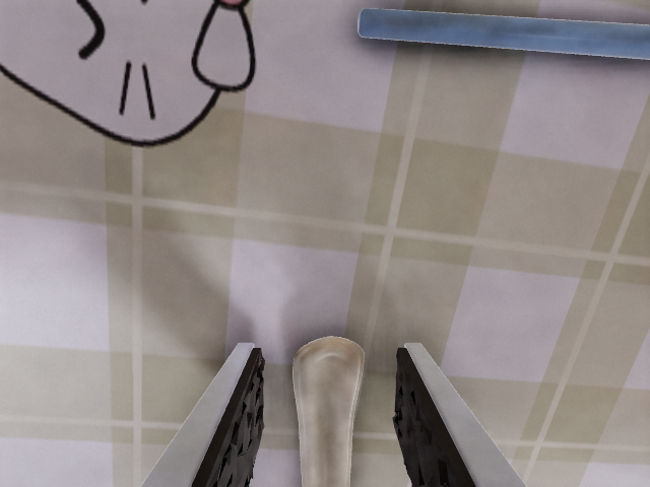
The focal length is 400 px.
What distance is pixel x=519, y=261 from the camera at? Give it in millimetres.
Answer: around 108 millimetres
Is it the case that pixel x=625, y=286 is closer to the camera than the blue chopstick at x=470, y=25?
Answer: nope
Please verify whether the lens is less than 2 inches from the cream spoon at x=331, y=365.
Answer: nope
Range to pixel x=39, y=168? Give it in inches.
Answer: around 3.5 inches
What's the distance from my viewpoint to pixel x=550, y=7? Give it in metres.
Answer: around 0.088 metres
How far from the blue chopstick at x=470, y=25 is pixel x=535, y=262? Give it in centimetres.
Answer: around 6.3 centimetres
